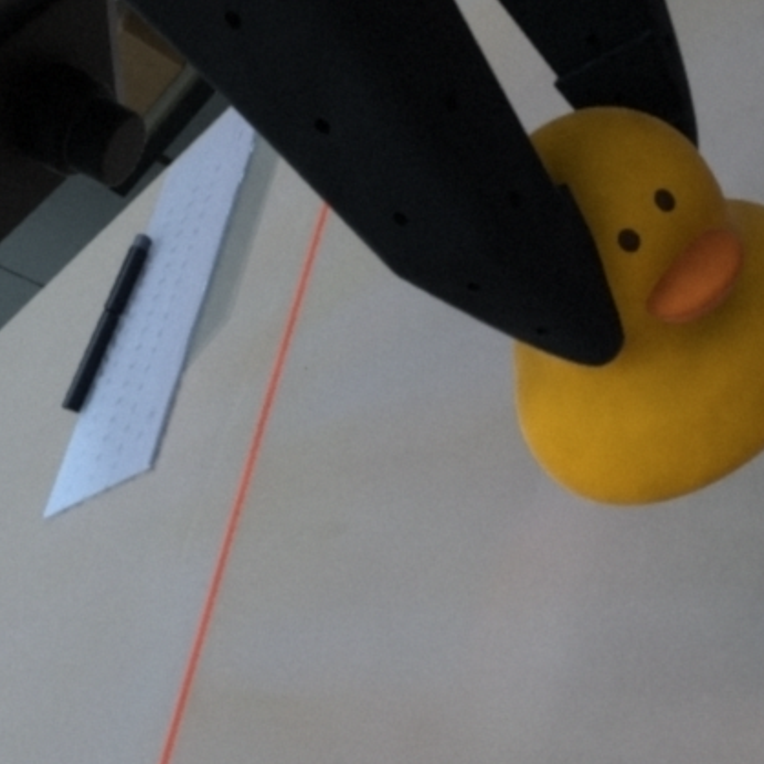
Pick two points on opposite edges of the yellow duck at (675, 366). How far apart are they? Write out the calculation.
True span ≈ 4.0 cm
Edges: (666, 500), (692, 144)
Apparent span = sqrt((692 - 666)^2 + (500 - 144)^2) = 357 px
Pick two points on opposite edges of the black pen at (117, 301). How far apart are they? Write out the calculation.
True span ≈ 13.8 cm
Edges: (70, 411), (146, 234)
Apparent span = sqrt((146 - 70)^2 + (411 - 234)^2) = 193 px
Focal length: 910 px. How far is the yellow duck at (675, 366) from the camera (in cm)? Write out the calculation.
Depth = focal length * true span / apparent span = 910 * 4.0 / 357 = 10.2 cm
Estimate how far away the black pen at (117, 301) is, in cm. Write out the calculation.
Depth = focal length * true span / apparent span = 910 * 13.8 / 193 = 65.1 cm
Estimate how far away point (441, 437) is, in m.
0.288
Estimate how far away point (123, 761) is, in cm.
37.1
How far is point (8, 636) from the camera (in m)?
0.566
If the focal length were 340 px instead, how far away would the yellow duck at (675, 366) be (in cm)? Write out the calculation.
Depth = focal length * true span / apparent span = 340 * 4.0 / 357 = 3.8 cm
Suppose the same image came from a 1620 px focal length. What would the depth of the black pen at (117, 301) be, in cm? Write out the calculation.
Depth = focal length * true span / apparent span = 1620 * 13.8 / 193 = 115.8 cm
